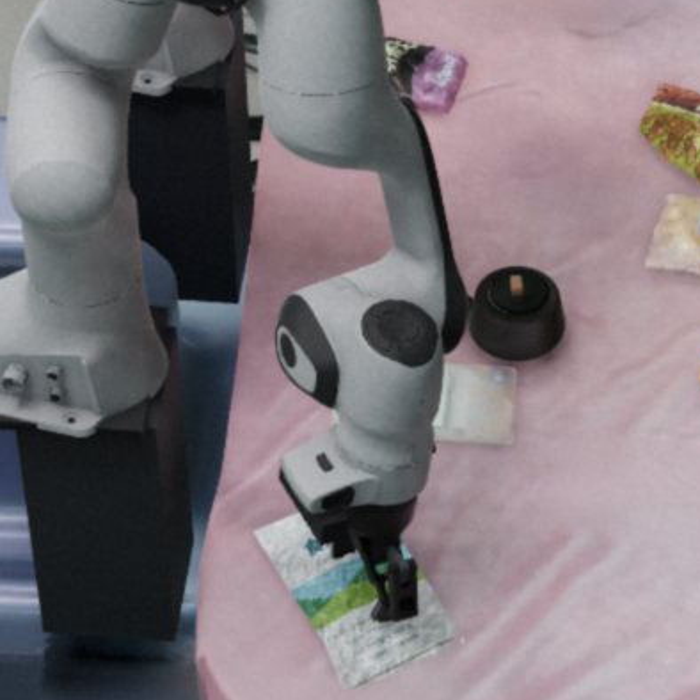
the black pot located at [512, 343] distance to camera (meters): 3.3
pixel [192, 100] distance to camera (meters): 3.7
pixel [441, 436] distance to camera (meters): 3.3
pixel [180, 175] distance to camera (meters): 3.7
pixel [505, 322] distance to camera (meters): 3.3
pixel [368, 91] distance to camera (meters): 2.8
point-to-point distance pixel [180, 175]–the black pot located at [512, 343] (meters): 0.6
